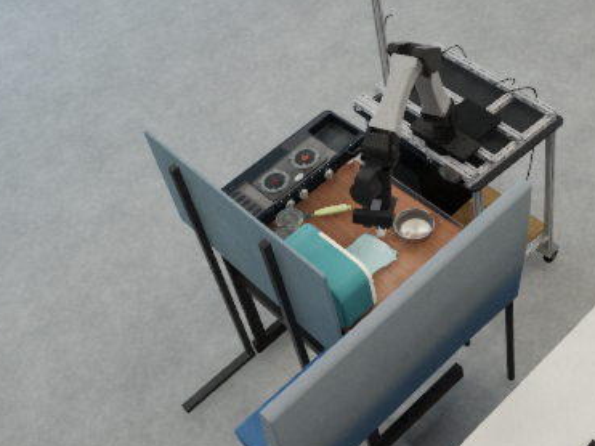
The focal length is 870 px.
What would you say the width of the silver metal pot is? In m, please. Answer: 0.10 metres
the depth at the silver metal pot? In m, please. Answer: 2.20 metres
